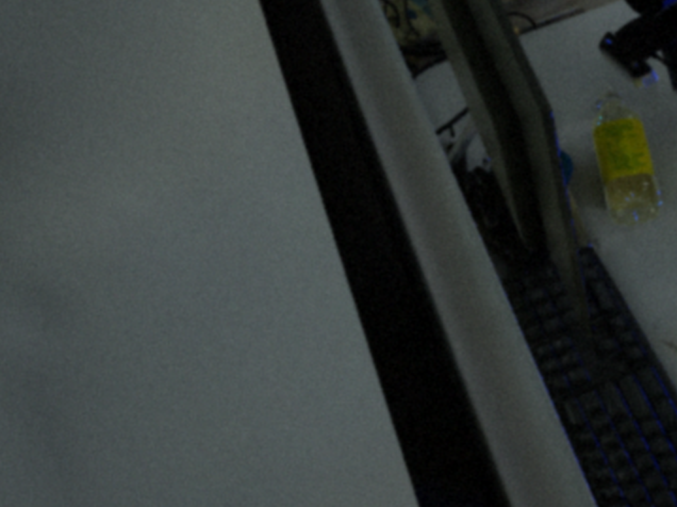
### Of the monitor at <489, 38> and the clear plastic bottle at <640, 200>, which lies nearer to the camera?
the monitor

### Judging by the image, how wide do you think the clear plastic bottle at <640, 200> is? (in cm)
5.4 centimetres

